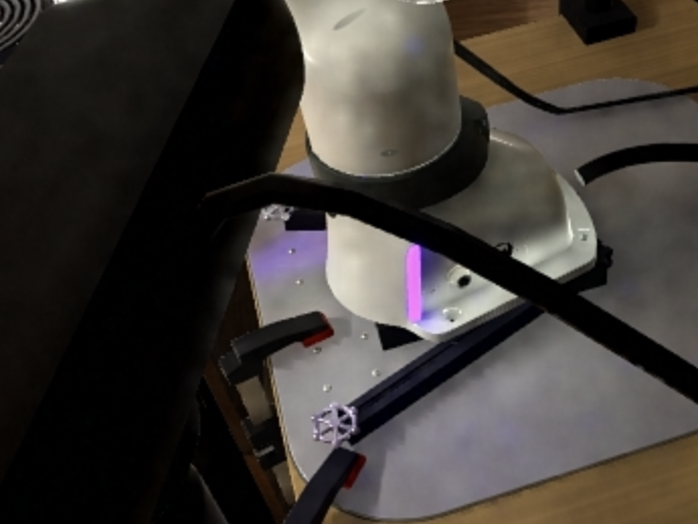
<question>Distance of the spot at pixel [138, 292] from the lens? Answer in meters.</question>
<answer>0.120</answer>
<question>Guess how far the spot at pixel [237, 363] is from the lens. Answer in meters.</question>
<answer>0.728</answer>
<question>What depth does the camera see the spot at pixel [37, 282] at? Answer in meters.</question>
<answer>0.116</answer>
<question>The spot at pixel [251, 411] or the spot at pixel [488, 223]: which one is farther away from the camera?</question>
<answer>spot at pixel [251, 411]</answer>
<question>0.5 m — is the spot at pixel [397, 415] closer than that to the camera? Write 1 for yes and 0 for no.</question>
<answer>0</answer>
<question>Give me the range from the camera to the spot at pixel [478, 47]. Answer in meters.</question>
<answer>1.009</answer>
